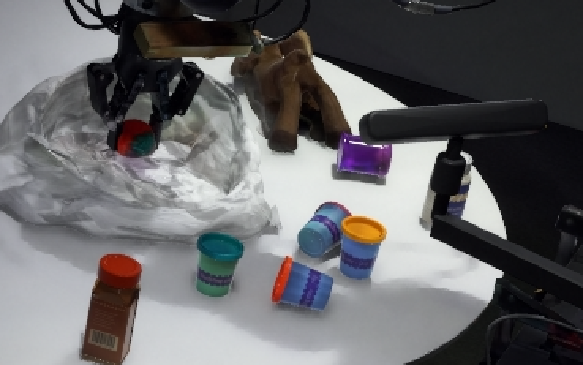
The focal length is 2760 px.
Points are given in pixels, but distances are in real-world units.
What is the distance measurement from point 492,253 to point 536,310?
37.6cm

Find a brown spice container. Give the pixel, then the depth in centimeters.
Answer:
(97,343), 276.9 centimeters

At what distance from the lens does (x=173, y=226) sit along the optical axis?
3.024 meters

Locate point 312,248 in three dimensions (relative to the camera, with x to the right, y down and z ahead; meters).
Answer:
(0.023, 0.074, 3.065)

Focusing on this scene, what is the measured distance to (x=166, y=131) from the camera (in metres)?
3.252

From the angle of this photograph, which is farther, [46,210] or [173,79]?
[173,79]

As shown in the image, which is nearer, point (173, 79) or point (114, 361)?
point (114, 361)

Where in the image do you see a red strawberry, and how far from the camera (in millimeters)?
(131, 144), 3143 millimeters

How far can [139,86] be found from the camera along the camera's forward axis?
122.72 inches

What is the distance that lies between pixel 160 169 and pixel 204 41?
0.709 ft

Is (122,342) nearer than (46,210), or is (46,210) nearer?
(122,342)

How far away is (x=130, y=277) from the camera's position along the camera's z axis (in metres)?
2.735

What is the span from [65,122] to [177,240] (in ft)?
0.921

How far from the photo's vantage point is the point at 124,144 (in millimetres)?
3143

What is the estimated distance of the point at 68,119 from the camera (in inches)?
127.27

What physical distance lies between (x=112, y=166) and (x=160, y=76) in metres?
0.123

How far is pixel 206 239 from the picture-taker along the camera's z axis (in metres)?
2.951

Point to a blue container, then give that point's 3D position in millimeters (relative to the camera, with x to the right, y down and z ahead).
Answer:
(324,234), at (37, 58, 3052)

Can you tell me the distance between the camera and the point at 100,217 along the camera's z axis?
3011 millimetres

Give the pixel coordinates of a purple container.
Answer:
(351, 150)

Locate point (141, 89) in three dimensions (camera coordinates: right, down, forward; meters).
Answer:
(-0.170, -0.106, 3.128)
